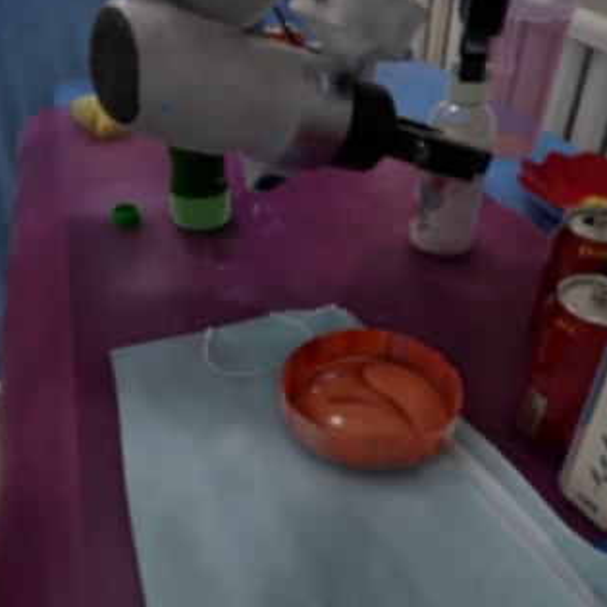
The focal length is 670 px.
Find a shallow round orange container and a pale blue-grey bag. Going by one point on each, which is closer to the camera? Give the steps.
Shallow round orange container: at (332, 409), depth ~ 45.5 cm
Pale blue-grey bag: at (291, 550), depth ~ 37.9 cm
Comparison: 37.9 < 45.5
Closer: pale blue-grey bag
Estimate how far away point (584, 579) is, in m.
0.379
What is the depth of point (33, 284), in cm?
64.0
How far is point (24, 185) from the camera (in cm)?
83.6
